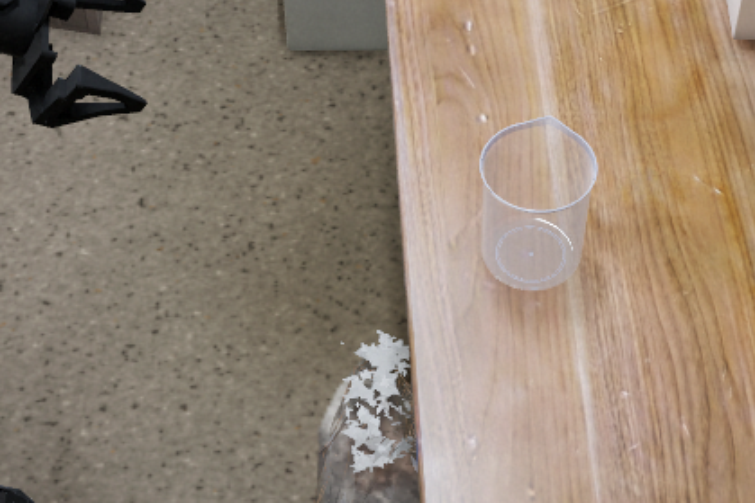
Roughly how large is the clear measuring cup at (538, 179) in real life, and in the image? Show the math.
True size ≈ 11.5 cm
Opposite edges: (537, 119), (541, 289)
Size in the image = √((541 - 537)² + (289 - 119)²) = 170 px
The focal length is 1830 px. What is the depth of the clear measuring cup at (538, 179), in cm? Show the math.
Distance = focal length × true size / size in the image = 1830 × 11.5 / 170 = 123.8 cm
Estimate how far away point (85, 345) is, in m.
2.251
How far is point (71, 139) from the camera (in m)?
2.451
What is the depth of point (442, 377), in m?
1.194
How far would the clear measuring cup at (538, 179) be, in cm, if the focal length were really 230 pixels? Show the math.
Distance = focal length × true size / size in the image = 230 × 11.5 / 170 = 15.6 cm
